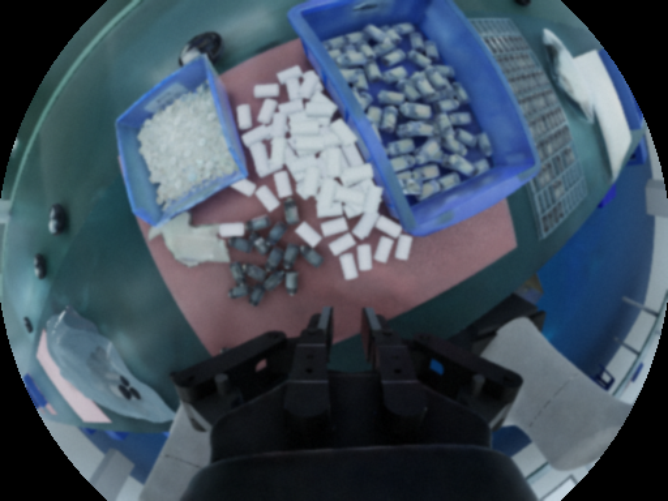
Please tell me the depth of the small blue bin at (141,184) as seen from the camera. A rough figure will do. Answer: The depth is 17 cm.
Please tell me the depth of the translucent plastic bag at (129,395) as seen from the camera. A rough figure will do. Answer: The depth is 27 cm.
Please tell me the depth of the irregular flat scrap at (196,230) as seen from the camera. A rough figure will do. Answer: The depth is 23 cm.
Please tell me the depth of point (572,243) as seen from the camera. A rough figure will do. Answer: The depth is 107 cm.
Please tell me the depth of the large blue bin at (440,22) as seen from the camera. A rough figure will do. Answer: The depth is 15 cm.
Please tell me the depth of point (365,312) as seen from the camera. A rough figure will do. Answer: The depth is 14 cm.
